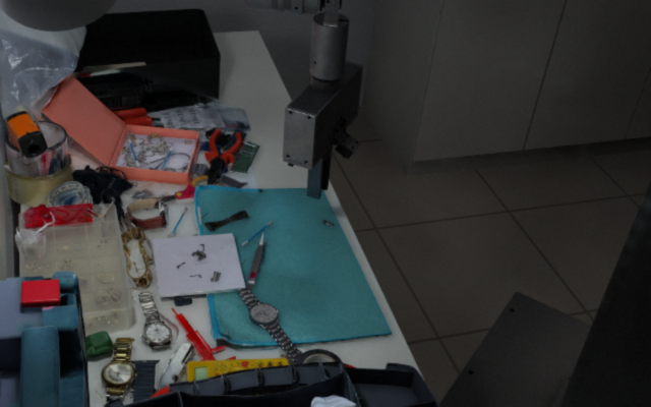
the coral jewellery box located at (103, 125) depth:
141 cm.
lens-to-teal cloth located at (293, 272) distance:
123 cm.
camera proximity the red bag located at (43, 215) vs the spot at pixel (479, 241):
The red bag located at (43, 215).
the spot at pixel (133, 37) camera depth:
167 cm.
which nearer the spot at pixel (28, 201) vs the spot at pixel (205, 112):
The spot at pixel (28, 201).
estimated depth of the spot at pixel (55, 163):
128 cm.
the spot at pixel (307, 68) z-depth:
294 cm.
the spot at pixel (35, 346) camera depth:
82 cm.
